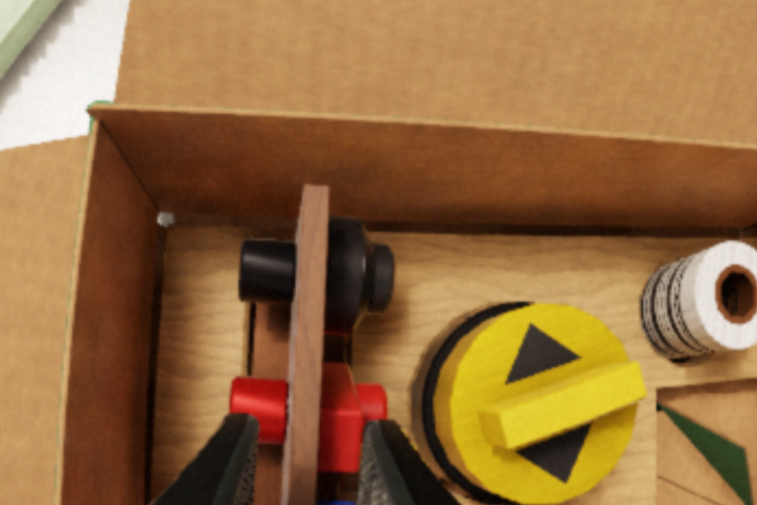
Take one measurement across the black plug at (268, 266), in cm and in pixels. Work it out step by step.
Real span ≈ 1.8 cm
Endpoints: (268, 238), (268, 303)
Apparent span = 303 - 238 = 65 px
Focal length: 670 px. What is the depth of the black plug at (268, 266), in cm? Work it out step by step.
Depth = focal length · real span / apparent span = 670 · 1.8 / 65 = 18.6 cm
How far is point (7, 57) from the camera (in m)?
0.243
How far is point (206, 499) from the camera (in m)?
0.078
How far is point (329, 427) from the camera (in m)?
0.150
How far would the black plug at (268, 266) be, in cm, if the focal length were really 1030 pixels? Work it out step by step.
Depth = focal length · real span / apparent span = 1030 · 1.8 / 65 = 28.5 cm
